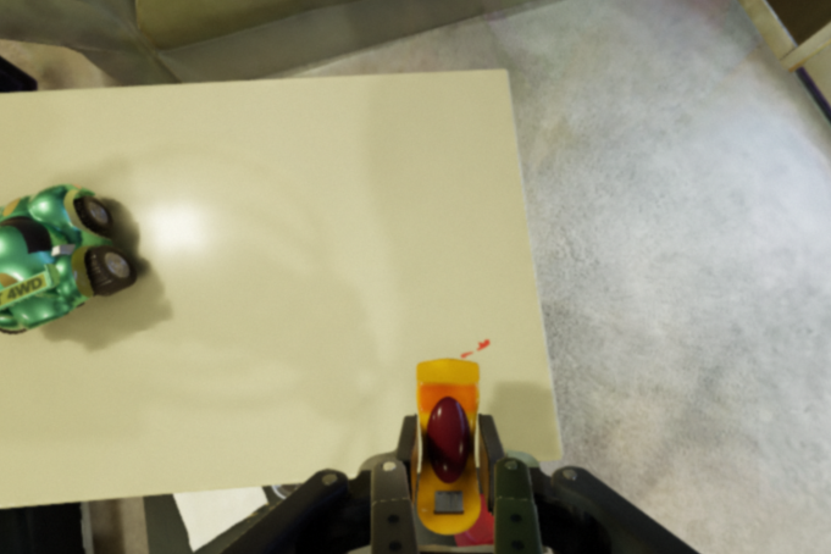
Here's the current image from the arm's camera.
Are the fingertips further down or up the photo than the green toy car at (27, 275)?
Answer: down
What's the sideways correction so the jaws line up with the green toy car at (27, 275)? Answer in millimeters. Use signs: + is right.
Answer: -215
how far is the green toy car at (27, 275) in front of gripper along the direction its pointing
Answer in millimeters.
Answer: 21
